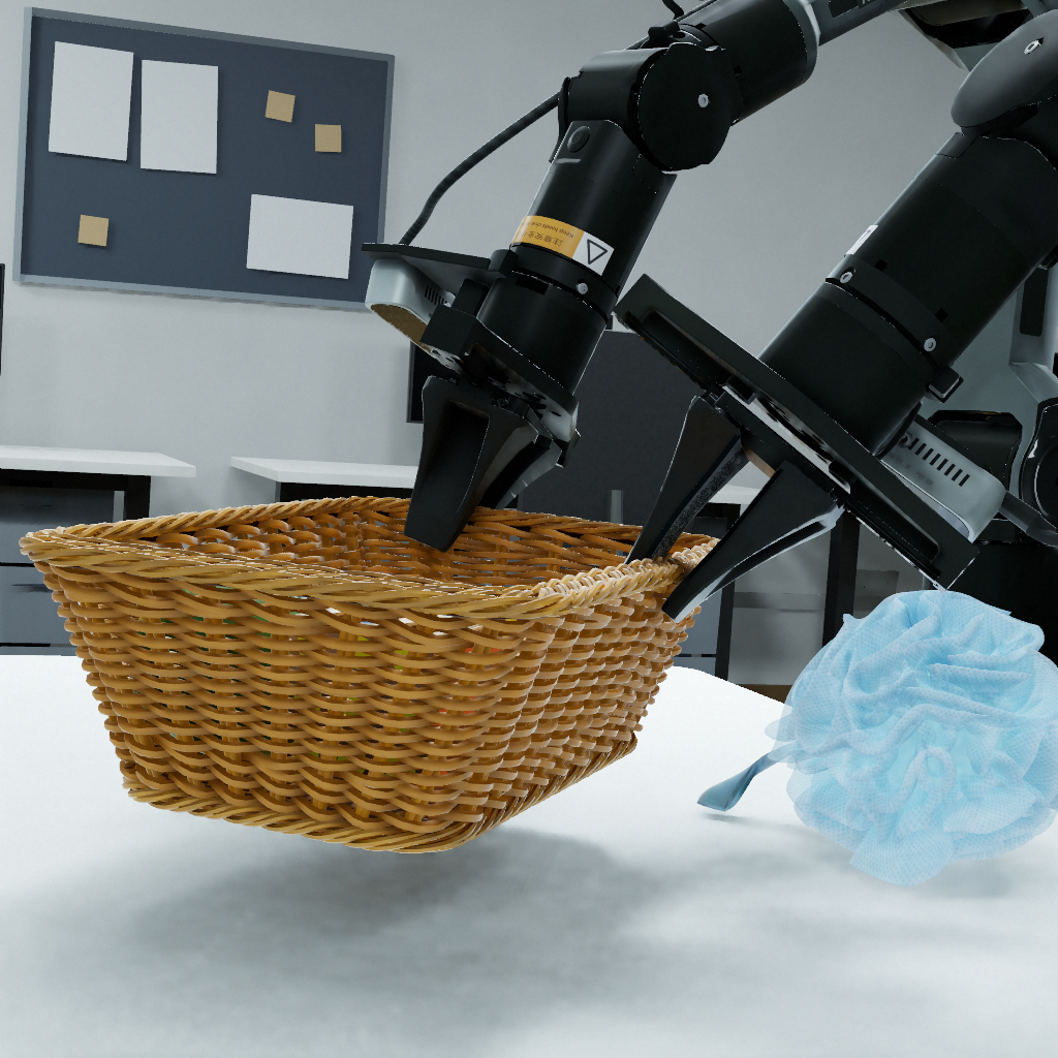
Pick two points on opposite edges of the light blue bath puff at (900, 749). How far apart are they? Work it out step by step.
Physical size ≈ 12.4 cm
Edges: (852, 866), (965, 594)
Size in the image = sqrt((965 - 852)^2 + (866 - 594)^2) = 295 px
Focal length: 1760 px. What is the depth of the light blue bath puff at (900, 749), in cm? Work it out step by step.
Depth = focal length * physical size / size in the image = 1760 * 12.4 / 295 = 74.0 cm
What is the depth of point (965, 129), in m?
0.661
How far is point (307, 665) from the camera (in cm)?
55.1
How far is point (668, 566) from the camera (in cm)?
65.2
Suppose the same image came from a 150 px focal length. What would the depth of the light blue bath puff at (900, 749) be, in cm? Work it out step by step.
Depth = focal length * physical size / size in the image = 150 * 12.4 / 295 = 6.3 cm
